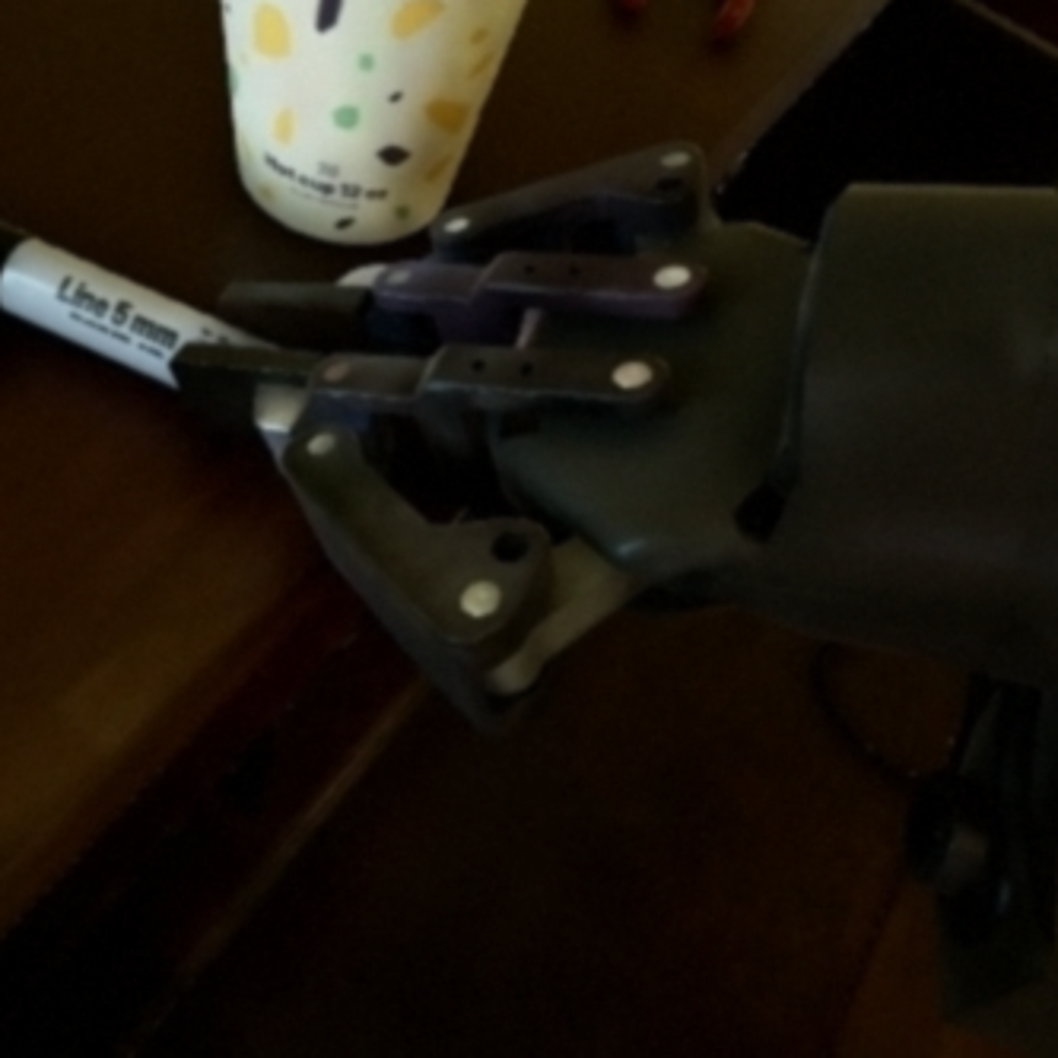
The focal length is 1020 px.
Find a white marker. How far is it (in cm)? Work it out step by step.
Pixel: (55, 281)
Opposite edges: (117, 359), (149, 289)
Size in pixels = √((149 − 117)² + (359 − 289)²) = 77 px
Real size ≈ 1.7 cm
Depth = focal length × real size / size in pixels = 1020 × 1.7 / 77 = 22.5 cm
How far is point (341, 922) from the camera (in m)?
0.41
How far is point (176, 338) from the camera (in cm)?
22.2
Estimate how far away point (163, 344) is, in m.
0.22
